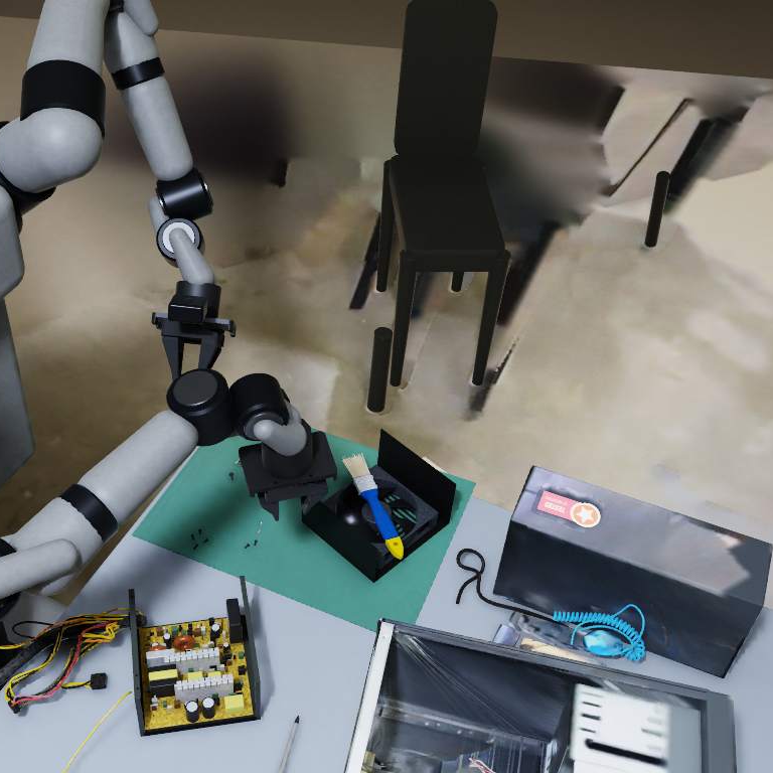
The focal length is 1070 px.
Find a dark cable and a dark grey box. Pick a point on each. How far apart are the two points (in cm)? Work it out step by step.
Dark cable: at (510, 607), depth ≈ 137.8 cm
Dark grey box: at (611, 548), depth ≈ 126.9 cm
Difference in the image plane ≈ 13.7 cm
Depth difference = 137.8 − 126.9 = 10.9 cm
Distance = √(difference in the image plane² + depth difference²) = √(13.7² + 10.9²) = 17.5 cm
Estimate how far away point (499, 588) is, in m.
1.388
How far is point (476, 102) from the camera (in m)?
2.596
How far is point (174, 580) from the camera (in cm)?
140.1
